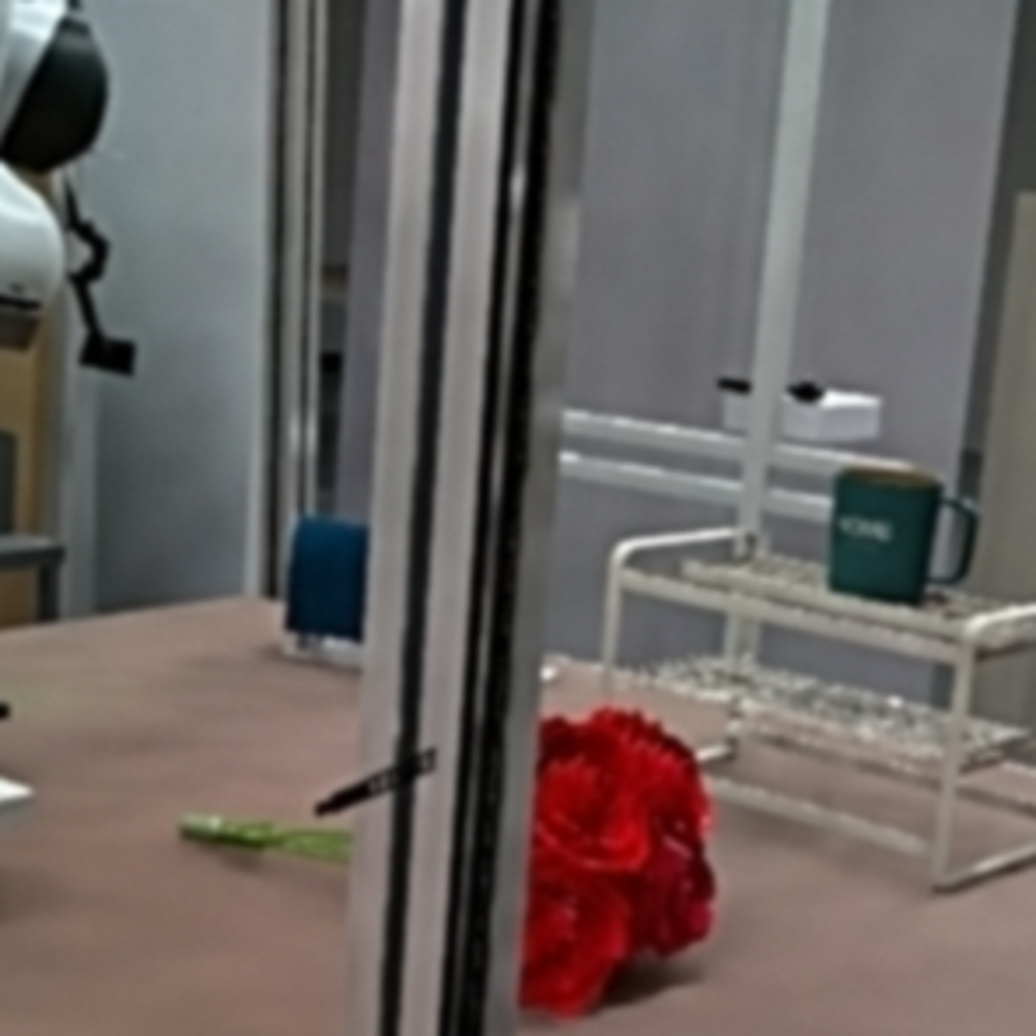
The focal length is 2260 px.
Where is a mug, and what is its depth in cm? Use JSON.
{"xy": [862, 540], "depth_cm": 161.2}
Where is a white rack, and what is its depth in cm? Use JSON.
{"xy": [750, 568], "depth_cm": 179.2}
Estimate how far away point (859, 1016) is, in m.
1.28
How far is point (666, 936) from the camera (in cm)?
127.9
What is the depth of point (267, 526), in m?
2.29
